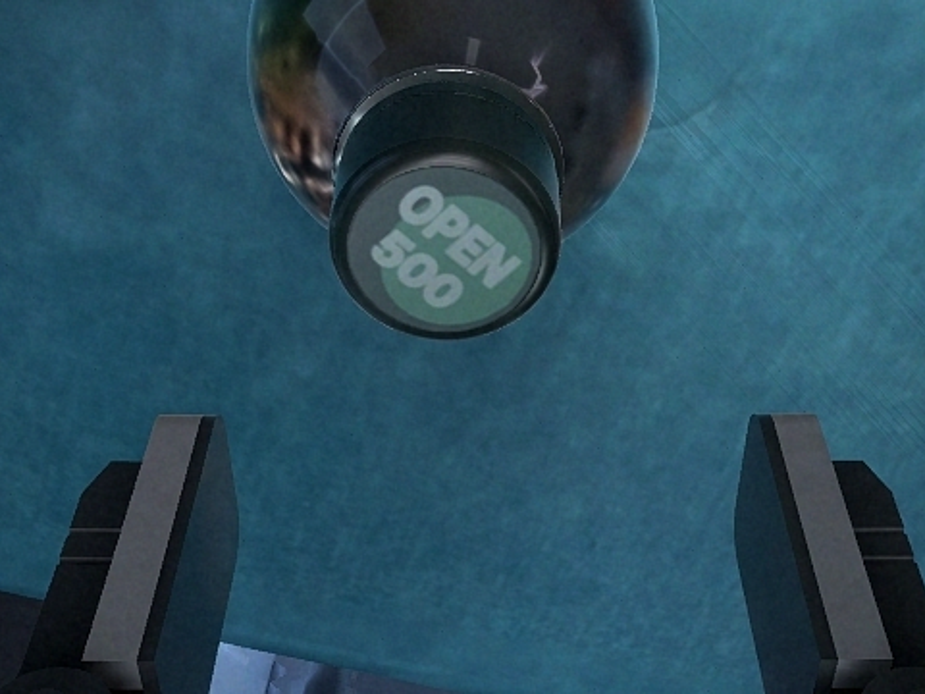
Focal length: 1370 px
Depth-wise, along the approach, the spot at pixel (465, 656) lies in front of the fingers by 209 millimetres.
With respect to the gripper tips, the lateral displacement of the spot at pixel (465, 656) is 7 millimetres left.
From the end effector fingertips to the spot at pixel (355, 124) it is 54 millimetres.
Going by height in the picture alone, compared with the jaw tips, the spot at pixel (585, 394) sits higher.
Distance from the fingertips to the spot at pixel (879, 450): 310 millimetres.
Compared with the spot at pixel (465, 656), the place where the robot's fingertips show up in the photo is higher.
